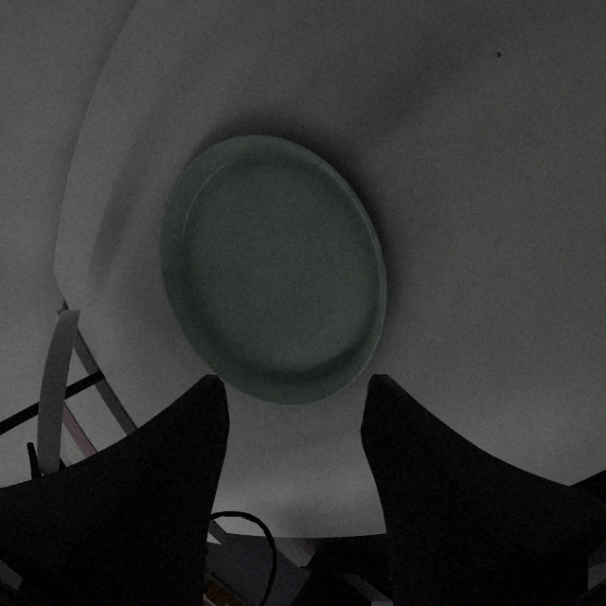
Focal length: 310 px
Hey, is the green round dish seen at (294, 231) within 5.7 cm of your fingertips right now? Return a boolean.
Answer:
false
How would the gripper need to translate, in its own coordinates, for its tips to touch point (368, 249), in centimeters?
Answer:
3.9 cm right, then 2.9 cm up, then 9.7 cm forward
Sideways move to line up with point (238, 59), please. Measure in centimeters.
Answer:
4.3 cm left
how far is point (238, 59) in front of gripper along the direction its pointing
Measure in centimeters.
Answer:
14.8 cm
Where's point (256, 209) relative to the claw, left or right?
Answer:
left
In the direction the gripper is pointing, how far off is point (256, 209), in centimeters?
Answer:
13.6 cm
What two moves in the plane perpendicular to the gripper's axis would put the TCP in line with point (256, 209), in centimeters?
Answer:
2.9 cm left, then 4.9 cm up
